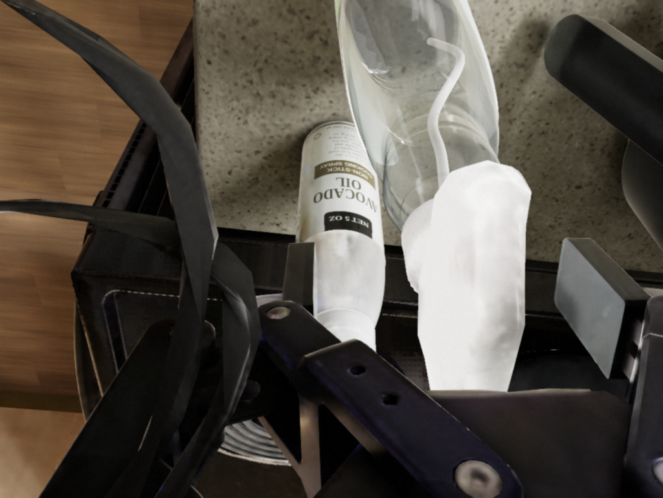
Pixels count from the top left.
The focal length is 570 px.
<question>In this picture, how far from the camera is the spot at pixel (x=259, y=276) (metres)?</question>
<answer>about 0.436 metres</answer>
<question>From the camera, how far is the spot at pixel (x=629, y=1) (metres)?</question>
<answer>about 0.348 metres</answer>
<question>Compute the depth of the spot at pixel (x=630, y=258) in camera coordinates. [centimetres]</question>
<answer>about 49.1 centimetres</answer>
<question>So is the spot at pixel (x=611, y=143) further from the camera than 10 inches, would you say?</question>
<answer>yes</answer>
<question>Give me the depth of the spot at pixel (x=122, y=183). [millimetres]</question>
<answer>about 496 millimetres</answer>
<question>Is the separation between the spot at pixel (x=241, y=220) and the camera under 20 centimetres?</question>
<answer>no</answer>
